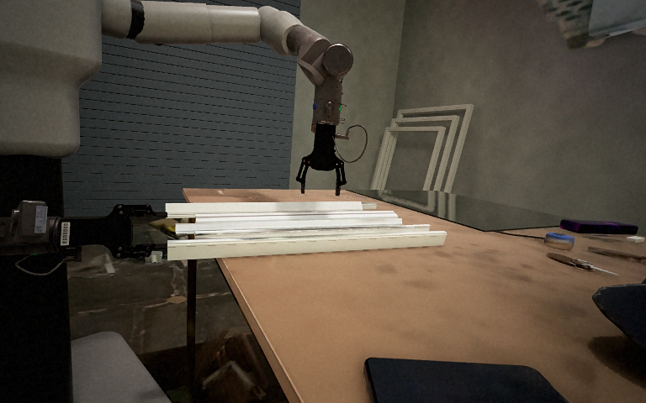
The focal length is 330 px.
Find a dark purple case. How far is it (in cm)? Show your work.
Pixel: (596, 227)
Opposite edges: (559, 225), (638, 228)
Span in the image = √((638 − 559)² + (228 − 225)²) = 79 px
Actual span ≈ 21.3 cm
Distance from the camera = focal length × actual span ÷ span in the image = 330 × 21.3 ÷ 79 = 89.0 cm
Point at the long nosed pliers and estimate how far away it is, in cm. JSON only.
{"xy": [630, 258], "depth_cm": 64.9}
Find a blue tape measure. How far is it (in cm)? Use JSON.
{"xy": [557, 238], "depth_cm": 69.5}
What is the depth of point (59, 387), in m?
0.734
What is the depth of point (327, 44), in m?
0.699
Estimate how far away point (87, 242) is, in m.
0.522
